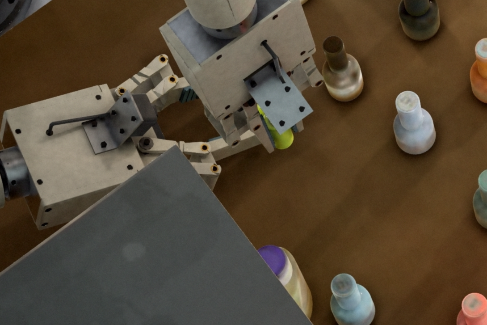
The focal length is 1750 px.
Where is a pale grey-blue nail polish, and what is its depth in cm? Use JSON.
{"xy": [406, 143], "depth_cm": 128.7}
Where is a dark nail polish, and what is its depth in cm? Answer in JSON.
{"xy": [417, 29], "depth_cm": 131.8}
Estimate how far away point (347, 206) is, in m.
1.302
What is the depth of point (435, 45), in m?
1.336
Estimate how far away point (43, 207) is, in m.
1.234
